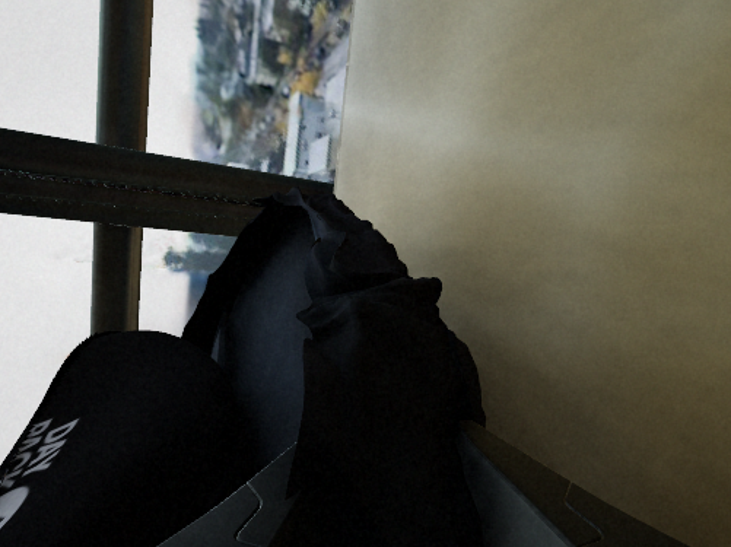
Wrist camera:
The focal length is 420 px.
nearer the camera? the spot at (295, 420) or the spot at (401, 517)
=> The spot at (401, 517) is the nearer one.
Depth check: which is nearer the camera, the spot at (358, 493) or the spot at (291, 304)?
=> Looks like the spot at (358, 493).
checking depth order, the spot at (63, 464) or the spot at (525, 515) nearer the camera?
=> That's the spot at (525, 515).
Estimate the true distance between the spot at (401, 517) and the spot at (525, 515).
=> Best guess: 20 millimeters.
